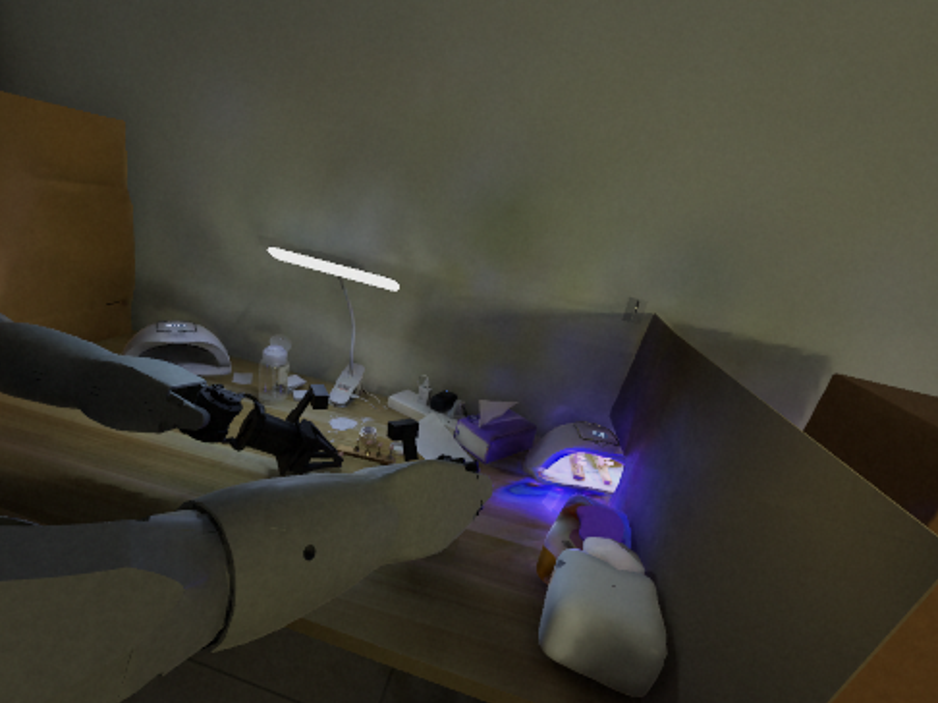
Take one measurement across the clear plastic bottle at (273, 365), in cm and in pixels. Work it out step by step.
Real size ≈ 15.7 cm
Edges: (271, 403), (276, 334)
Size in pixels = √((276 - 271)² + (403 - 334)²) = 69 px
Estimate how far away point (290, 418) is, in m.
0.73
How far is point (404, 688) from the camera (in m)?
1.16
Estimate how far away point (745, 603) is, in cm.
37.8
